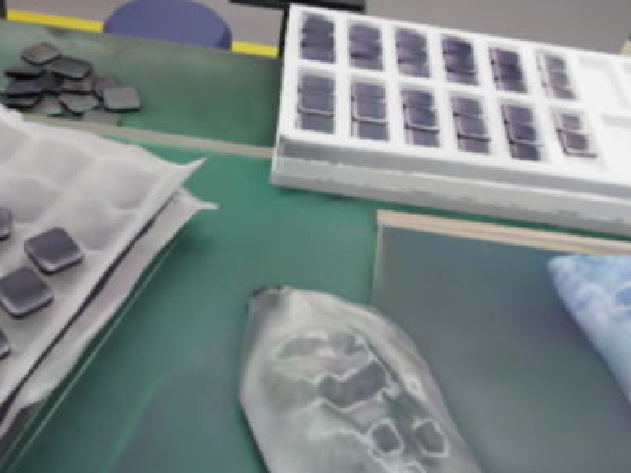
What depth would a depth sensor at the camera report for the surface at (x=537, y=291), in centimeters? 81.2 cm
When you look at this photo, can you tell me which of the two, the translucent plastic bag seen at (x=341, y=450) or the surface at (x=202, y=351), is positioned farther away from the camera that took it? The surface at (x=202, y=351)
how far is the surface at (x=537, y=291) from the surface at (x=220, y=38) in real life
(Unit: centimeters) 107.5 cm
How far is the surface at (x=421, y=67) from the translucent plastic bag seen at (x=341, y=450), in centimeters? 57.5 cm
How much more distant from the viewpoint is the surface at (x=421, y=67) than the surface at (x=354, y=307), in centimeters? 30.2 cm
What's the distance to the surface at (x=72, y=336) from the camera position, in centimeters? 62.8 cm
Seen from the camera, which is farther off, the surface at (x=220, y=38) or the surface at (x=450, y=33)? The surface at (x=220, y=38)
